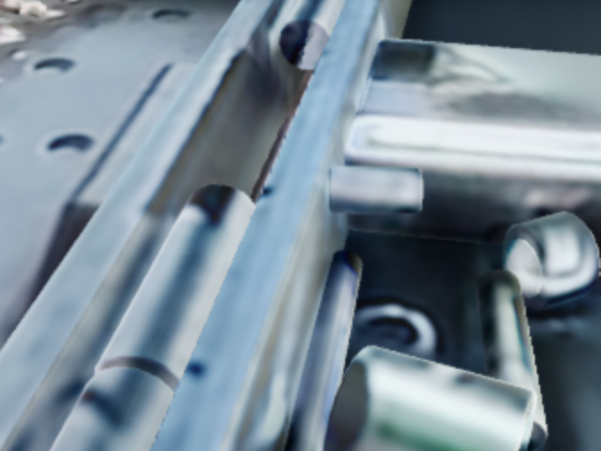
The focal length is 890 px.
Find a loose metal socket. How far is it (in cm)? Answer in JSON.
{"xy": [569, 246], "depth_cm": 19.1}
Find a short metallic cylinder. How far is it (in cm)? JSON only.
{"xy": [378, 412], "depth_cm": 14.3}
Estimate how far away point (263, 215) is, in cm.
17.2
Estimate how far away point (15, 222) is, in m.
0.240
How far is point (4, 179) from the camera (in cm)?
25.7
